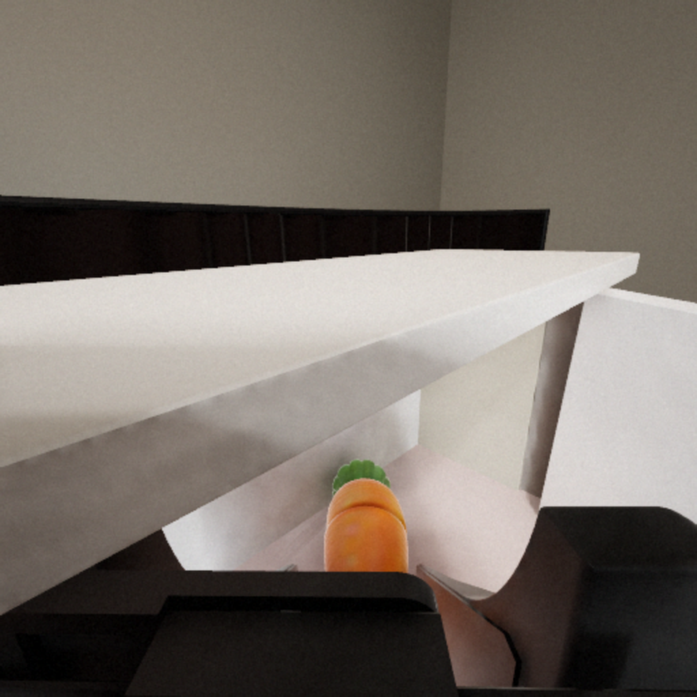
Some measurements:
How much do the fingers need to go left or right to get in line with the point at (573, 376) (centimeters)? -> 9.6 cm to the right.
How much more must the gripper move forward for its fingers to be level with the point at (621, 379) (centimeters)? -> 2.0 cm.
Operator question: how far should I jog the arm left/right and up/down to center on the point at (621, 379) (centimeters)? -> 10.3 cm to the right / 7.9 cm up.
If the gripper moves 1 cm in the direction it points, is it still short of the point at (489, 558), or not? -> Yes.
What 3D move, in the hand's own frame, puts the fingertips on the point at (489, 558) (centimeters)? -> 6.3 cm to the right / 1.3 cm down / 2.1 cm forward.
